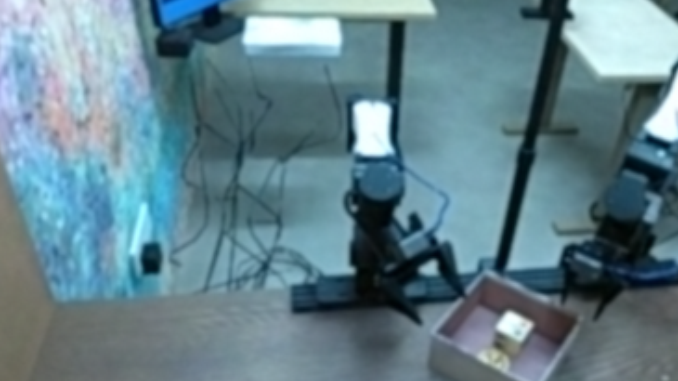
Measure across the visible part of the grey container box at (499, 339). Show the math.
Physical span: about 20.0 cm
Edges: (449, 311), (556, 371)
Span in pixels = sqrt((556 - 449)^2 + (371 - 311)^2) = 123 px
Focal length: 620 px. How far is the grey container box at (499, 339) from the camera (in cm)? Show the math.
Distance from the camera = focal length * physical span / span in pixels = 620 * 20.0 / 123 = 100.8 cm
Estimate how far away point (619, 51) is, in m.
2.19
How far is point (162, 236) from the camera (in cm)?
203.7
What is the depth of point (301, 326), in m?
1.12
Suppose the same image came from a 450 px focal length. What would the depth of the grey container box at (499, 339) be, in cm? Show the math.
Distance from the camera = focal length * physical span / span in pixels = 450 * 20.0 / 123 = 73.2 cm
